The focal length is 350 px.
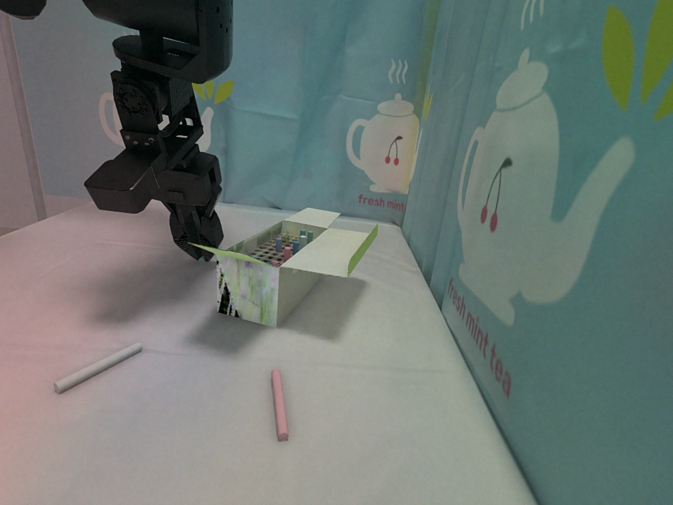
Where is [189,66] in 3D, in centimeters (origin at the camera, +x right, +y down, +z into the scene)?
(-13.6, -17.3, 32.2)

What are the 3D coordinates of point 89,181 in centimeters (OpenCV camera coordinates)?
(-22.7, -6.6, 32.0)

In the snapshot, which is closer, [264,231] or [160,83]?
[160,83]

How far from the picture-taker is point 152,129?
35.2 centimetres

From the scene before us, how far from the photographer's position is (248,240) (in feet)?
1.486

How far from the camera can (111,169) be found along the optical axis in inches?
13.11

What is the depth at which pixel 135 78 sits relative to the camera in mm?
328

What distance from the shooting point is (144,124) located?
34.9 cm

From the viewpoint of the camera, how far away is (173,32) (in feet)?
1.026

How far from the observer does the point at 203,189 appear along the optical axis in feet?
1.403

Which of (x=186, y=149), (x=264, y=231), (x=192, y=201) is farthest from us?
(x=264, y=231)

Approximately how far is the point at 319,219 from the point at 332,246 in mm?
129

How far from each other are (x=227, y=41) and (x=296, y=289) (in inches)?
10.92

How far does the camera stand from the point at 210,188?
0.445 metres

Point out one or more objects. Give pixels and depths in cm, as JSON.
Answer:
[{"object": "chalk box", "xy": [263, 270], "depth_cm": 37.9}, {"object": "pink chalk stick", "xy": [280, 426], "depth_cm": 26.2}, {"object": "white chalk stick", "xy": [124, 354], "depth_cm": 32.2}]

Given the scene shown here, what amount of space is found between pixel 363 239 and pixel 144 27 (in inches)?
12.89

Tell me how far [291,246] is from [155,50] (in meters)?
0.271
